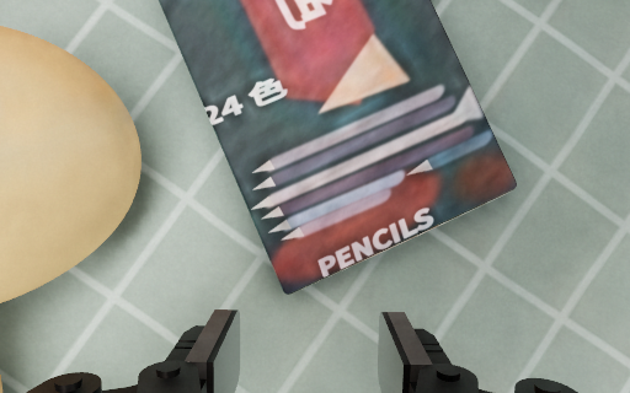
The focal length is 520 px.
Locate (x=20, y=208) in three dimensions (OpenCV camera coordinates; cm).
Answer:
(-7.5, 0.3, 13.3)

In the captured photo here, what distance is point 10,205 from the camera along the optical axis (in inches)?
5.14

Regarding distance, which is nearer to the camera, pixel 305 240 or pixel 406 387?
pixel 406 387

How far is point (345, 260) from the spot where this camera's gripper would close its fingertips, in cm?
4.3

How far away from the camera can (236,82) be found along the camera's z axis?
189mm

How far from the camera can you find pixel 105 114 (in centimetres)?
15.9

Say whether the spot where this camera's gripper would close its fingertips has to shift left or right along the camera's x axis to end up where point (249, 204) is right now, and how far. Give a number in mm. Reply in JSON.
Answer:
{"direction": "left", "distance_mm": 22}

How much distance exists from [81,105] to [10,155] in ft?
0.091

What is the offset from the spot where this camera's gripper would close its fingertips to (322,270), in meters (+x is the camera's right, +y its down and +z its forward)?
(0.004, -0.018, 0.035)

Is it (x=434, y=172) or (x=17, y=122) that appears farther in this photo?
(x=434, y=172)

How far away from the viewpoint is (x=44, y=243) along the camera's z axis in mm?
143

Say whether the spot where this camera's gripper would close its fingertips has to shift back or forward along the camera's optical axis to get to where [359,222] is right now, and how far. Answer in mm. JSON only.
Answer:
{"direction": "forward", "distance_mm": 36}

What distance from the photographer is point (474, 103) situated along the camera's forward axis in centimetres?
18.9

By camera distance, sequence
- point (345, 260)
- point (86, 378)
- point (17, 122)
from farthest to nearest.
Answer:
point (345, 260)
point (17, 122)
point (86, 378)

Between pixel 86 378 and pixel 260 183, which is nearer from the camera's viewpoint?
pixel 86 378

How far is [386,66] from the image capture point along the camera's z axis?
0.190 metres

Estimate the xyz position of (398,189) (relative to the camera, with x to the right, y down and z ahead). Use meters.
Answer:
(0.030, -0.002, 0.187)

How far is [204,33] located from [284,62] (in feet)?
0.102

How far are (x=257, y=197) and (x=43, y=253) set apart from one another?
71mm

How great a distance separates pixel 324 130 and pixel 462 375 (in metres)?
0.103

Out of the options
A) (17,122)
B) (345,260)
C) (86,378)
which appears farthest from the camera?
(345,260)

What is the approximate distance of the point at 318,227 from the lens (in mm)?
186

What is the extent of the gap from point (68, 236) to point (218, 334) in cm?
5.5

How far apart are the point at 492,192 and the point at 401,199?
33 millimetres

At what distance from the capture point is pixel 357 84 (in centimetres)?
19.0

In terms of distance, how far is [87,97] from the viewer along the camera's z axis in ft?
0.506

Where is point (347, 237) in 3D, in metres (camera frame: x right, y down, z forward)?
(0.012, 0.015, 0.186)
